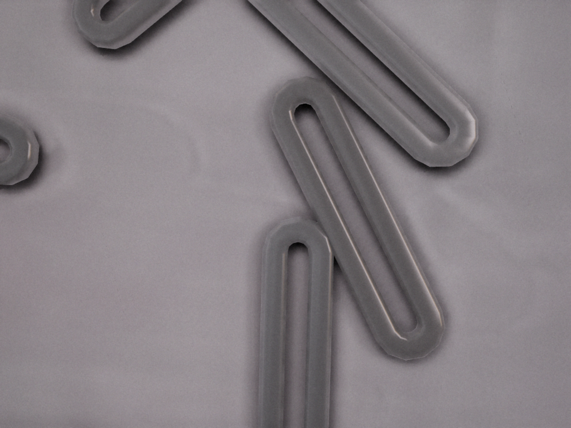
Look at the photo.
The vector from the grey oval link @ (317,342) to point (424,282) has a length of 24 millimetres.
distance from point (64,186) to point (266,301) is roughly 48 millimetres
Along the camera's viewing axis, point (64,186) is 111 millimetres out.
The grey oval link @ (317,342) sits 105 millimetres from the camera.
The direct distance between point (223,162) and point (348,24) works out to 36 millimetres.
